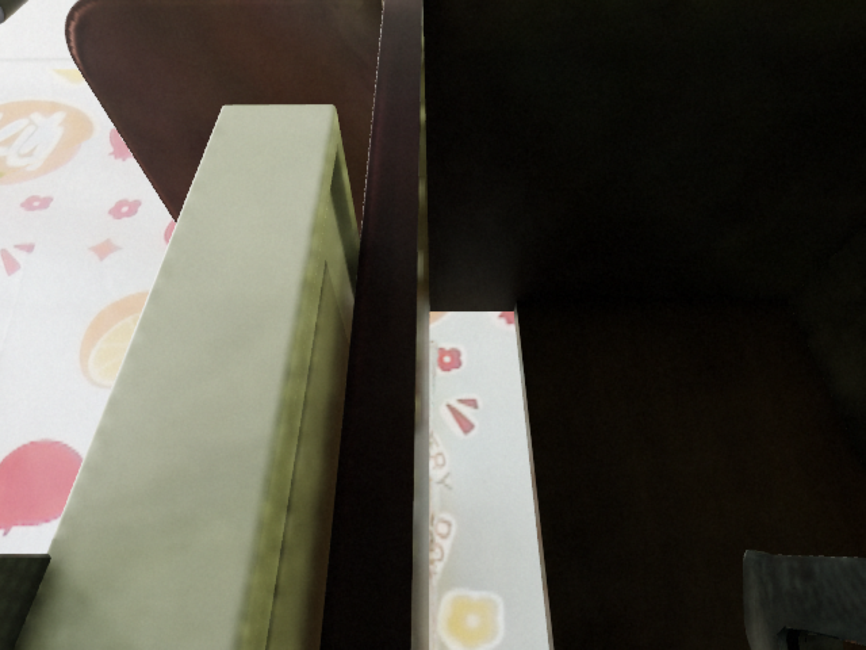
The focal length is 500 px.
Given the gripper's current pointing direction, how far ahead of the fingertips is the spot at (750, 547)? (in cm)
17.5 centimetres
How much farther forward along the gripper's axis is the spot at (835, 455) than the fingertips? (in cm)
19.8 centimetres
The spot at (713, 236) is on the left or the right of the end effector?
right
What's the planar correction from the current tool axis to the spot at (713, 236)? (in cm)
right 14.8 centimetres and up 9.9 centimetres
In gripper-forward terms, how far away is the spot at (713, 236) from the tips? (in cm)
19.5 centimetres
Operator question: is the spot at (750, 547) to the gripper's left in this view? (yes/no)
no
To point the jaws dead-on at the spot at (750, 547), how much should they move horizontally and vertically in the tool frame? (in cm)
right 15.1 centimetres and down 6.1 centimetres
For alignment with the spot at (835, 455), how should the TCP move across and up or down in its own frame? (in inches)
right 8.4 inches and down 0.8 inches
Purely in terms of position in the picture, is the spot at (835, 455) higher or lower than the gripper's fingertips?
higher
